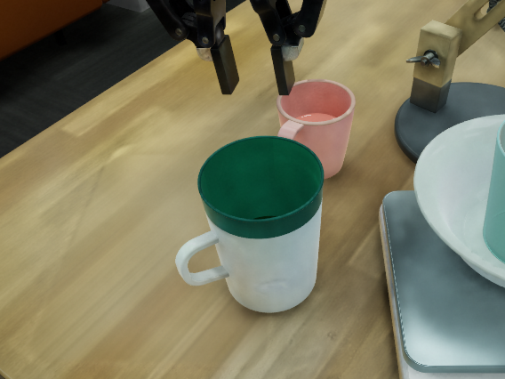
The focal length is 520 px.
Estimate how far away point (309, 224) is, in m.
0.304
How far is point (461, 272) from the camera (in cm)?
34.3
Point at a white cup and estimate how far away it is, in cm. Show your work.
Pixel: (250, 176)
Endpoints: (237, 300), (282, 137)
Size in pixels = √((282 − 237)² + (300 − 137)²) = 169 px
Physical size ≈ 11.4 cm
Depth = focal length × physical size ÷ size in pixels = 520 × 11.4 ÷ 169 = 35.1 cm
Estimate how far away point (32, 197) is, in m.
0.449
